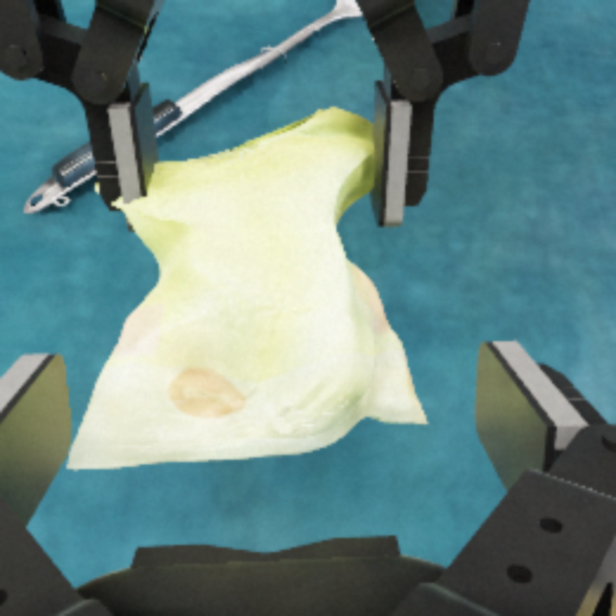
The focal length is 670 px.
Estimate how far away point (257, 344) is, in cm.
15.6
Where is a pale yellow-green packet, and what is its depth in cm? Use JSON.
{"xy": [245, 332], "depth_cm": 15.5}
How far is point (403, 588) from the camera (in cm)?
7.2
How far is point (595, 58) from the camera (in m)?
0.38
